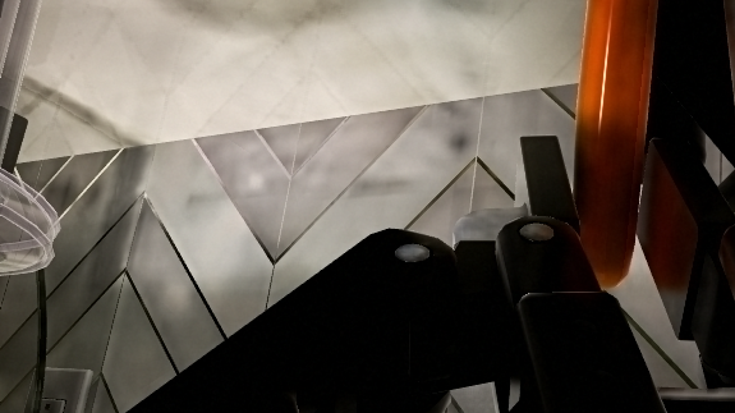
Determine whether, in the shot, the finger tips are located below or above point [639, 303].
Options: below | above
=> above
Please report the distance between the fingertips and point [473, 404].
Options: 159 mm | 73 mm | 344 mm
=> 344 mm
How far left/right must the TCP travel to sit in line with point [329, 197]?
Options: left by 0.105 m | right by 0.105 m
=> left by 0.105 m
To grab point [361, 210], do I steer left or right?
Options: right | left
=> left
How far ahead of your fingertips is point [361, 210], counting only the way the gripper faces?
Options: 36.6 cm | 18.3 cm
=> 36.6 cm
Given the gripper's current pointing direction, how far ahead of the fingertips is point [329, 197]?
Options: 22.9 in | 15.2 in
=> 15.2 in
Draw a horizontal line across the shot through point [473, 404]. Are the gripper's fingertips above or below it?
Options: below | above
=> above
